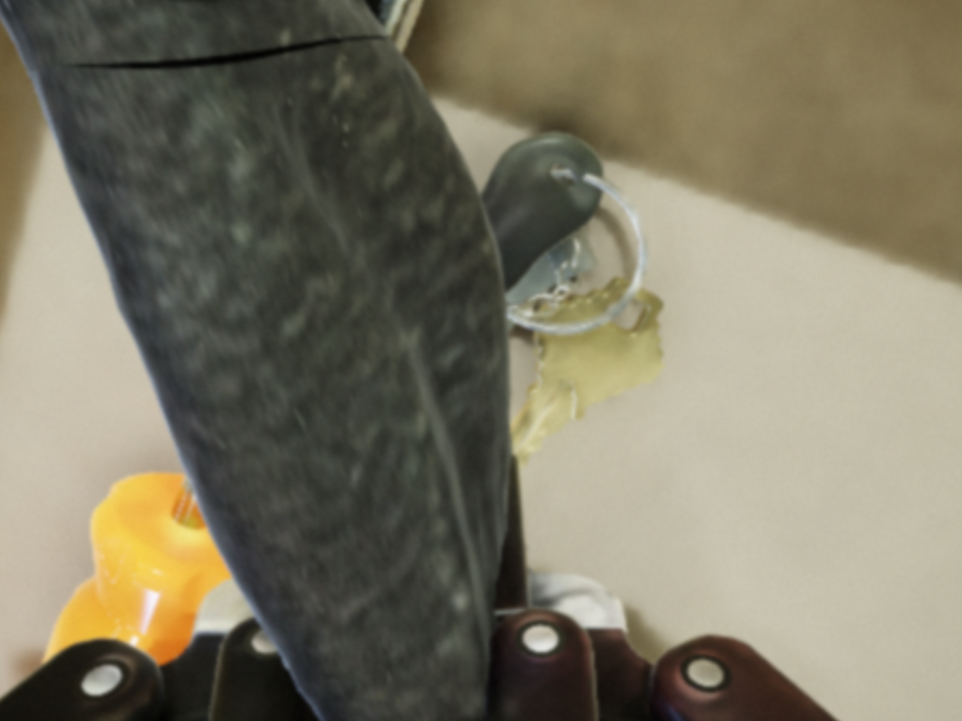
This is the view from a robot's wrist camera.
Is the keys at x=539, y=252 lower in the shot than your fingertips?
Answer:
No.
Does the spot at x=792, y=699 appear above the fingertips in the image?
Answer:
No.
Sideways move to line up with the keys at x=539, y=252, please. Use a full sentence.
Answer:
I need to move sideways to line up with the keys at x=539, y=252, and the move is 19 mm to the right.
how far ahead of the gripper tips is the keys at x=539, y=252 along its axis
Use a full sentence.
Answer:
Measured along the approach axis, the fingertips are short of the keys at x=539, y=252 by 19 mm.
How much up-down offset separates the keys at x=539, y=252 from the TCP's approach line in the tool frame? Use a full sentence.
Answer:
The gripper-frame vertical offset from the gripper line to the keys at x=539, y=252 comes out to 33 mm up.
